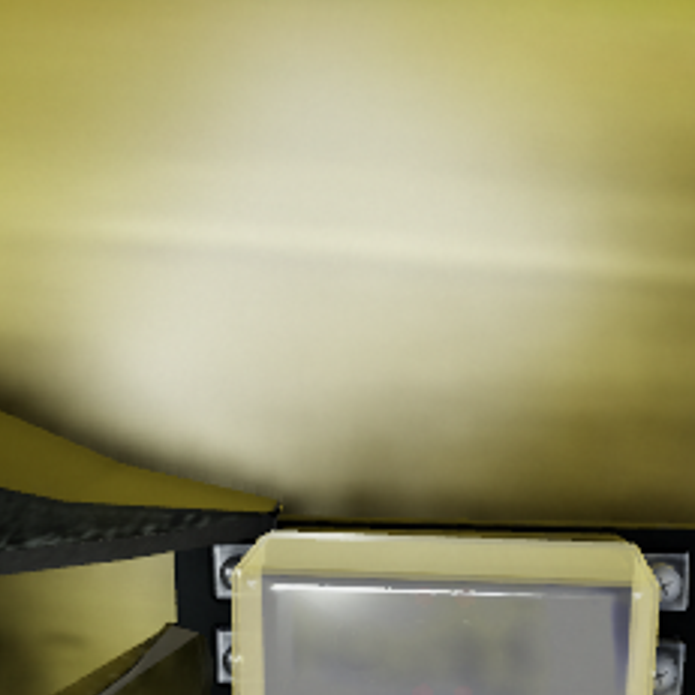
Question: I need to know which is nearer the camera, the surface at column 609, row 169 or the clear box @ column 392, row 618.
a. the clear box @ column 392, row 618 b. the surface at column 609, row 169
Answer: a

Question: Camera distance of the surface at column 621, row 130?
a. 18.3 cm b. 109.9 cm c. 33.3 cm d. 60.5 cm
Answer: a

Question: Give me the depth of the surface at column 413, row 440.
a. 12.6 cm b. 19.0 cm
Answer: b

